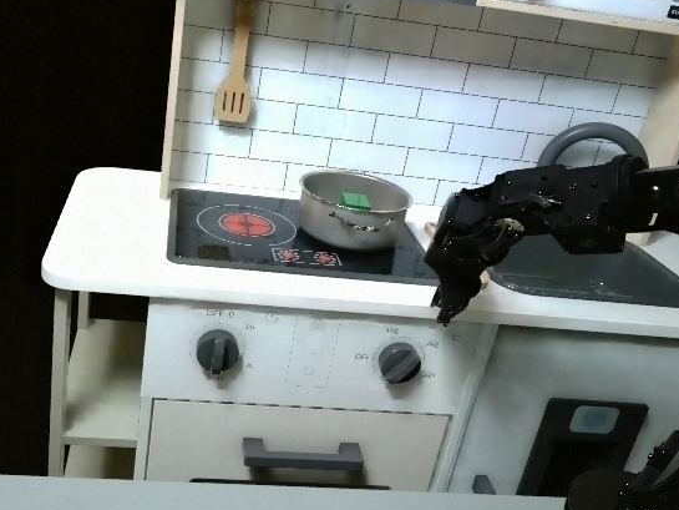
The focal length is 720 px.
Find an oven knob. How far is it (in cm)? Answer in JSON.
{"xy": [405, 360], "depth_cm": 67.4}
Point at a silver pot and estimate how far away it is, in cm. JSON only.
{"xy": [370, 233], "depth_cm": 72.3}
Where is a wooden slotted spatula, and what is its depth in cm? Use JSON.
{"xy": [236, 77], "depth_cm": 81.4}
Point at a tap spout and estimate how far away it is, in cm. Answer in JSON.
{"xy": [614, 130], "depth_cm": 84.3}
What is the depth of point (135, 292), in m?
0.629
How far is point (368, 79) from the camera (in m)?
0.851
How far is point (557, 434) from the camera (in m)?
0.740
